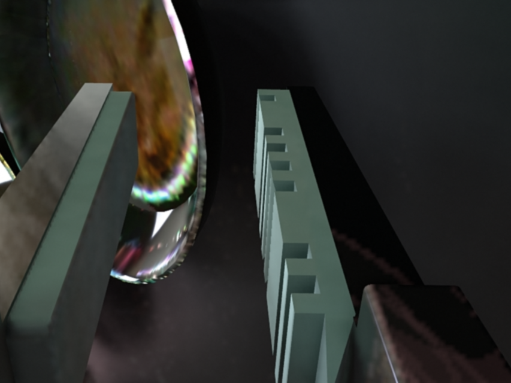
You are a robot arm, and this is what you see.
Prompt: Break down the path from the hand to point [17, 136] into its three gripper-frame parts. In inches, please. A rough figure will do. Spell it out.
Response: Left two inches; down one inch; forward three inches

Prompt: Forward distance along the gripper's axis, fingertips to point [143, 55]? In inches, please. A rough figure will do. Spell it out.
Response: Two inches

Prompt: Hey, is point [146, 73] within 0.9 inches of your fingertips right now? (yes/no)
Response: No

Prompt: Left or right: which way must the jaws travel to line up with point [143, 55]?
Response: Left

